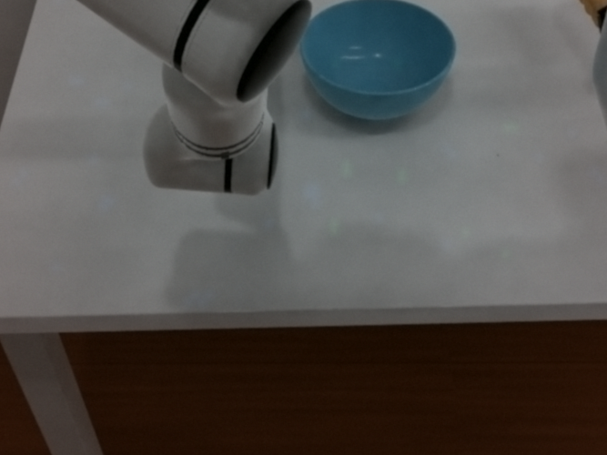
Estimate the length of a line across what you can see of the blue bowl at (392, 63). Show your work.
Actual size ≈ 14.8 cm
Edge pixels: (302, 58), (454, 58)
Apparent size = 454 - 302 = 152 px
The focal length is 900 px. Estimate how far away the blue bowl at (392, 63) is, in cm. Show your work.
Depth = focal length × actual size / apparent size = 900 × 14.8 / 152 = 87.6 cm
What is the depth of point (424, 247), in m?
0.785
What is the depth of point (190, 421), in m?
1.491
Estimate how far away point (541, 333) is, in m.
1.577
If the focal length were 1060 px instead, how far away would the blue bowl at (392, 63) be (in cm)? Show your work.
Depth = focal length × actual size / apparent size = 1060 × 14.8 / 152 = 103.2 cm
